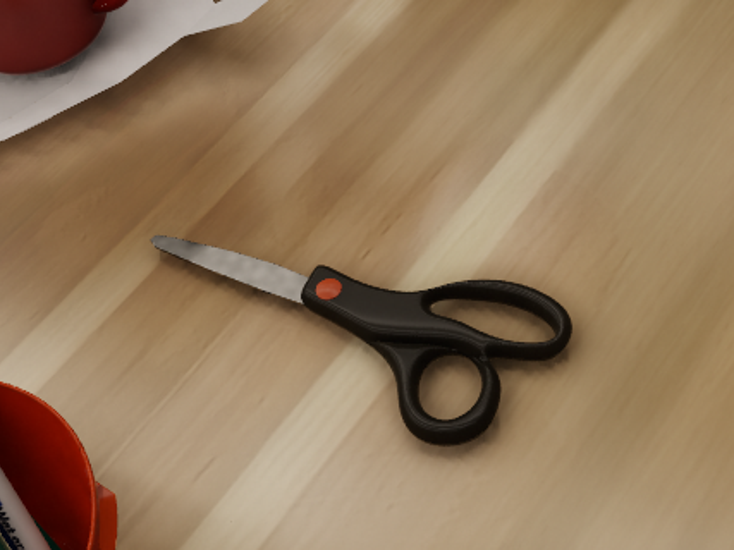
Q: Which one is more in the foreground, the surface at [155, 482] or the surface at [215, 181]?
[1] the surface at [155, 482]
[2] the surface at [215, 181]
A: 1
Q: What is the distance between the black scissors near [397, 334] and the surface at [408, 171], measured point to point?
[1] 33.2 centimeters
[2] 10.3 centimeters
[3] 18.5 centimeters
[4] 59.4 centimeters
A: 2
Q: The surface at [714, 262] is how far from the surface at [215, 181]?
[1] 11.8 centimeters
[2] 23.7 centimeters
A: 2
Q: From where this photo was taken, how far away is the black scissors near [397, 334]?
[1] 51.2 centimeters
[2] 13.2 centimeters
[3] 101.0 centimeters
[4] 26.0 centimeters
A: 1
